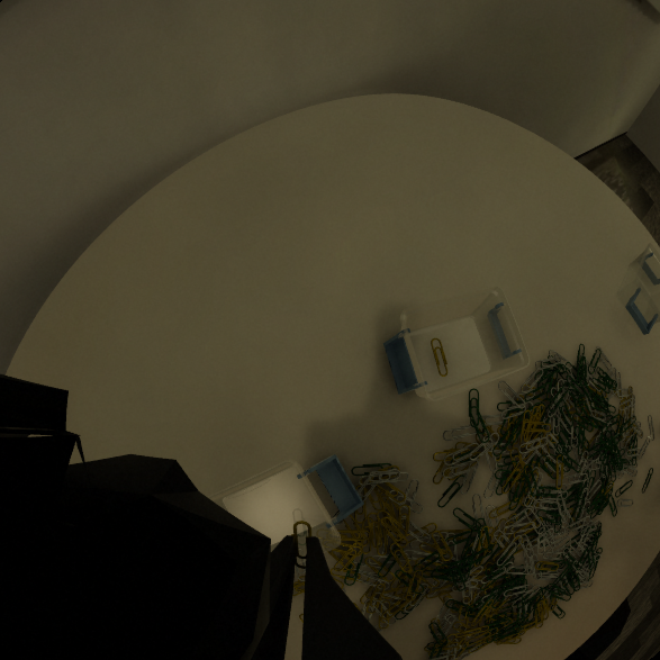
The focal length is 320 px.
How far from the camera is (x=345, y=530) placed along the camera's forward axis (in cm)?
18.9

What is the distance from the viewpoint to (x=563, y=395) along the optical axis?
20.5 cm

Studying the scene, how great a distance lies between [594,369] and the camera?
217mm

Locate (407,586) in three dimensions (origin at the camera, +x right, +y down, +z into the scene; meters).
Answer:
(0.055, 0.185, 0.173)

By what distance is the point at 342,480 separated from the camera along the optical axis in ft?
0.602

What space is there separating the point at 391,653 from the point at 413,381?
0.172 metres

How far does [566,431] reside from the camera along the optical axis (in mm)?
203

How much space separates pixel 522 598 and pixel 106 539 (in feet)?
0.986

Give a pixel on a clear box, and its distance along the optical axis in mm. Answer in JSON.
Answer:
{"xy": [473, 336], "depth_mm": 229}

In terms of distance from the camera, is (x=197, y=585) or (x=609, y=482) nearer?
(x=197, y=585)

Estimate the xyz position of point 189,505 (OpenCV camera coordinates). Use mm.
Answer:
(-8, 10, 15)

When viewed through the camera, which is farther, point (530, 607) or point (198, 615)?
point (530, 607)

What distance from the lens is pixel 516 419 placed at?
205 mm

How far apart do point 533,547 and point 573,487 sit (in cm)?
6.1

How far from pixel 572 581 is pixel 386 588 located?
0.582ft

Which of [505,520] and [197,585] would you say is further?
[505,520]

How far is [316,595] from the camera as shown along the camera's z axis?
64mm

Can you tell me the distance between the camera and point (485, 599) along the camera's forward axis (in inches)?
6.44
